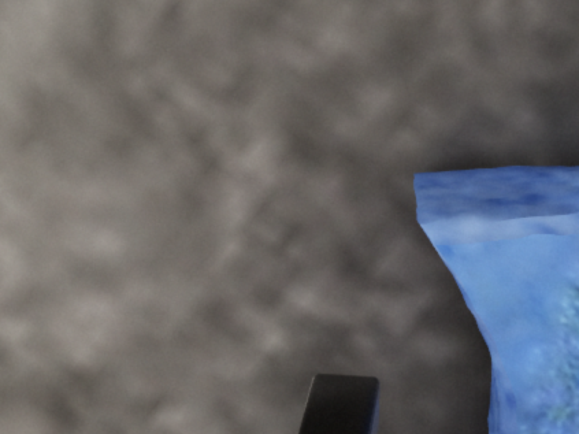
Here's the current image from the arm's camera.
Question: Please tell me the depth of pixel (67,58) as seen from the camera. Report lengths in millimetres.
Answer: 174 millimeters

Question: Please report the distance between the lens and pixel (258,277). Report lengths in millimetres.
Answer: 179 millimeters

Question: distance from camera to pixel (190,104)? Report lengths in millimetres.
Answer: 174 millimeters

